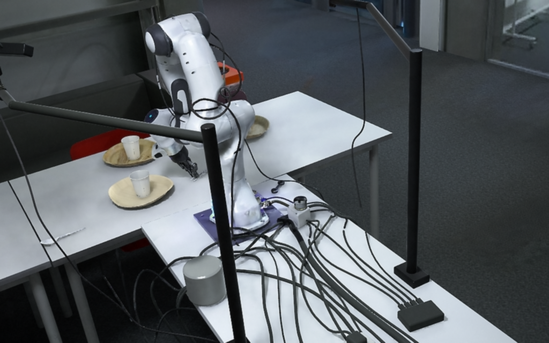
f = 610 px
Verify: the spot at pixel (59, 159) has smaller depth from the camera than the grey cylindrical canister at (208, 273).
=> No.
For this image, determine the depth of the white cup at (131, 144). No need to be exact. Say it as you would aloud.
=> Two hundred sixty-two centimetres.
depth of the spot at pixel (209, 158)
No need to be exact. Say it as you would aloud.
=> One hundred twenty-six centimetres.
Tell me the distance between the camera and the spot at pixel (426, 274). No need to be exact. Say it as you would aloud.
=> One hundred seventy-one centimetres.
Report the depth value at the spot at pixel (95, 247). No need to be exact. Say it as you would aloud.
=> Two hundred ten centimetres.
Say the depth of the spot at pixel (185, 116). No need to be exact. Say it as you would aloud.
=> Two hundred fifteen centimetres.
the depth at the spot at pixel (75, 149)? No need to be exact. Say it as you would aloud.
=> Two hundred eighty-three centimetres.
